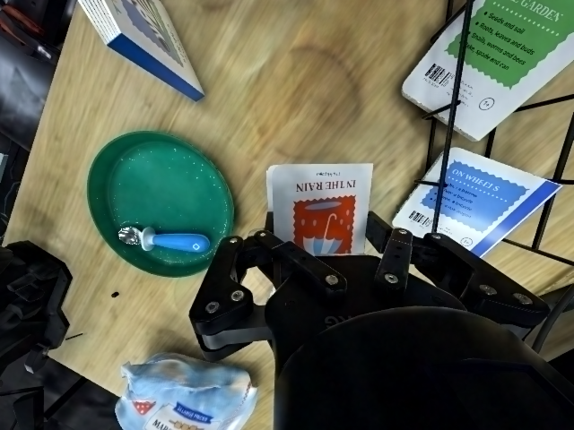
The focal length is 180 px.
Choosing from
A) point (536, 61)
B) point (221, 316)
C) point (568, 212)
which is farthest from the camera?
point (568, 212)

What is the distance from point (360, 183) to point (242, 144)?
145mm

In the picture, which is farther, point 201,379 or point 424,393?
point 201,379

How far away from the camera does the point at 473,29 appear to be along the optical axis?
0.15 meters

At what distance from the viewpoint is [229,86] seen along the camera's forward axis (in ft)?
0.65

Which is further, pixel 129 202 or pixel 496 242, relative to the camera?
pixel 129 202

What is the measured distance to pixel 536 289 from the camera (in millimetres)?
233

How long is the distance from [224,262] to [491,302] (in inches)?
4.64

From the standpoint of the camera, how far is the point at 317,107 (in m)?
0.20

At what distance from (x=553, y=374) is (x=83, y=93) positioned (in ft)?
1.26

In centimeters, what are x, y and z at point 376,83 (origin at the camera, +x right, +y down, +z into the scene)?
(9.4, -13.9, 18.6)

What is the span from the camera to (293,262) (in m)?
0.09

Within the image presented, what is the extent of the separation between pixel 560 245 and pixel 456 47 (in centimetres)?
26.8

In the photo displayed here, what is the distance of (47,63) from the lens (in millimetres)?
250

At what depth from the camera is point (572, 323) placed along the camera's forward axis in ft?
0.79

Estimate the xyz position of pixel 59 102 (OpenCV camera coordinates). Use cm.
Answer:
(-27.9, -13.8, 21.6)

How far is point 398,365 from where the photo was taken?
0.108 feet

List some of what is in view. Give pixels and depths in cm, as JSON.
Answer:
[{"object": "book", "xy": [160, 56], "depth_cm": 13.8}, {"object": "black wire rack", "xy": [465, 32], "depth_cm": 12.9}]
